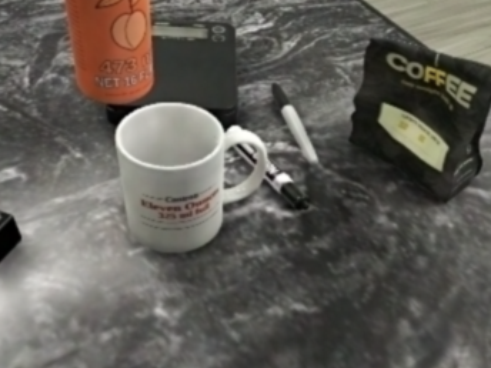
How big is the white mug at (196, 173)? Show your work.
Actual size ≈ 11.9 cm
Endpoints: (123, 185), (266, 162)
Size in the image = √((266 - 123)² + (185 - 162)²) = 145 px
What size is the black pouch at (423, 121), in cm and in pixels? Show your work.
Actual size ≈ 12.5 cm
Endpoints: (354, 104), (480, 136)
Size in the image = √((480 - 354)² + (136 - 104)²) = 130 px
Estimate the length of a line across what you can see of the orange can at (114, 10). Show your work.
Actual size ≈ 6.6 cm
Endpoints: (67, 18), (149, 5)
Size in the image = √((149 - 67)² + (18 - 5)²) = 83 px
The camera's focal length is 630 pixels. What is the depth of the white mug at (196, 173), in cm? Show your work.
Depth = focal length · actual size / size in the image = 630 · 11.9 / 145 = 51.7 cm
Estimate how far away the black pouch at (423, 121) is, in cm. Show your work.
Depth = focal length · actual size / size in the image = 630 · 12.5 / 130 = 60.6 cm
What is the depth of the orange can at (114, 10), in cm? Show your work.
Depth = focal length · actual size / size in the image = 630 · 6.6 / 83 = 50.1 cm
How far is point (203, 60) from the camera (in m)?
0.681
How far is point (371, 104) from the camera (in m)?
0.605
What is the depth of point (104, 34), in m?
0.510
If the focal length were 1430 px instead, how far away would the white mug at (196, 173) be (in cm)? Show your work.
Depth = focal length · actual size / size in the image = 1430 · 11.9 / 145 = 117.4 cm
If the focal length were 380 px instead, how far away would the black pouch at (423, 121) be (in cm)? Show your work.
Depth = focal length · actual size / size in the image = 380 · 12.5 / 130 = 36.5 cm
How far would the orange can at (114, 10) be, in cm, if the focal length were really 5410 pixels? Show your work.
Depth = focal length · actual size / size in the image = 5410 · 6.6 / 83 = 430.2 cm
